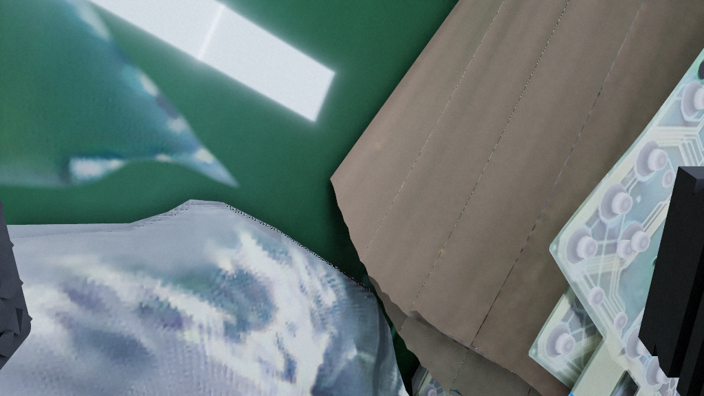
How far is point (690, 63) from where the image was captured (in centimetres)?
24.4

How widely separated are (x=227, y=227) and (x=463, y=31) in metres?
0.205

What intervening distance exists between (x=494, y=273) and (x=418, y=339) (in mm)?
106

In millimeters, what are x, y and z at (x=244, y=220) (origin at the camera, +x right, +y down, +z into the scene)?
(-63, 13, 350)

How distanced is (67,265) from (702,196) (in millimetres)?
301

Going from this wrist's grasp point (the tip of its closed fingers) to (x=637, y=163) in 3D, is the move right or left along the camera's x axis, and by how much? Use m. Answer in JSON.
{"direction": "right", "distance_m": 0.093}

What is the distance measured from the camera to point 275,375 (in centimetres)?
34.3

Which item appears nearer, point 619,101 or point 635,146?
point 635,146

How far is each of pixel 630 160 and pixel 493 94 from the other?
0.521 ft

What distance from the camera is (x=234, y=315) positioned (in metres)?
0.332

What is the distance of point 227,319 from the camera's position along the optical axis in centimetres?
33.0

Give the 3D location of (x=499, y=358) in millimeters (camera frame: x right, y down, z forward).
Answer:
(62, 67, 248)

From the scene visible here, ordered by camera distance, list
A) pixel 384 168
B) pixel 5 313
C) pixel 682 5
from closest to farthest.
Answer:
pixel 5 313 → pixel 682 5 → pixel 384 168

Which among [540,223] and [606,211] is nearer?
[606,211]

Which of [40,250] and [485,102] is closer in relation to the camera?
[40,250]

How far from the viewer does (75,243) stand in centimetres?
30.7

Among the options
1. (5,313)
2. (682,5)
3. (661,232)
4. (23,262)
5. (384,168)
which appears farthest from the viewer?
(384,168)

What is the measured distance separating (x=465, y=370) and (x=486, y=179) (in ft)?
0.345

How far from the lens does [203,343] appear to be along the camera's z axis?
0.325 meters

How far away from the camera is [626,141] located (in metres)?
0.251

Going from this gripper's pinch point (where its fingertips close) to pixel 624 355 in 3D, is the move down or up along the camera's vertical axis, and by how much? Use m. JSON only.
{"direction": "down", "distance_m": 0.049}

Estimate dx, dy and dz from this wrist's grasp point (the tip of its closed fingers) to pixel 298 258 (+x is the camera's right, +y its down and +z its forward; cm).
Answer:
(-3.2, 3.0, 29.3)

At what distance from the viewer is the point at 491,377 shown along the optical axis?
311 mm

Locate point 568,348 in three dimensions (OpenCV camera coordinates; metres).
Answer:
(0.070, 0.049, 0.194)

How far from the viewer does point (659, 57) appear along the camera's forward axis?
26.0cm

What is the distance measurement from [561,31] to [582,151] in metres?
0.089

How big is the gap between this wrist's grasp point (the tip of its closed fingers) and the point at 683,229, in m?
0.040
